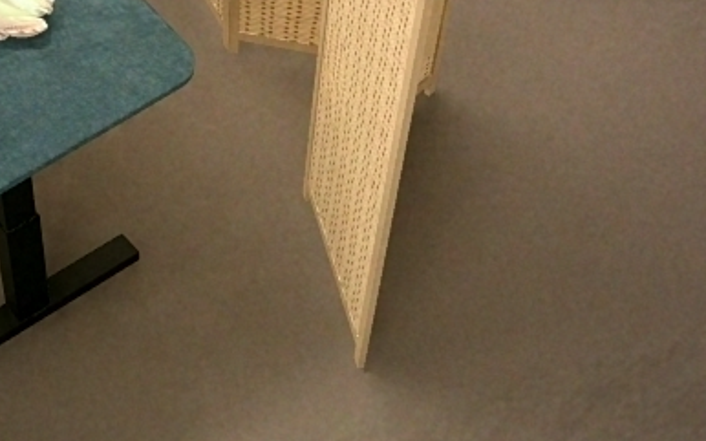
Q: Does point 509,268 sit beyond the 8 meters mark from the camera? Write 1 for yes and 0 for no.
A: 0
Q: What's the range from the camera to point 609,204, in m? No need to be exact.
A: 3.6 meters
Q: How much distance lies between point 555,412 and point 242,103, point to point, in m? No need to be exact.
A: 1.1 meters
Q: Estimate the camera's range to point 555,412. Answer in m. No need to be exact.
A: 3.3 meters
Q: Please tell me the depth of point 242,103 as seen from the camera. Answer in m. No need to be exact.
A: 3.7 meters
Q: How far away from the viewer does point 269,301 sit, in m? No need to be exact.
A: 3.4 meters
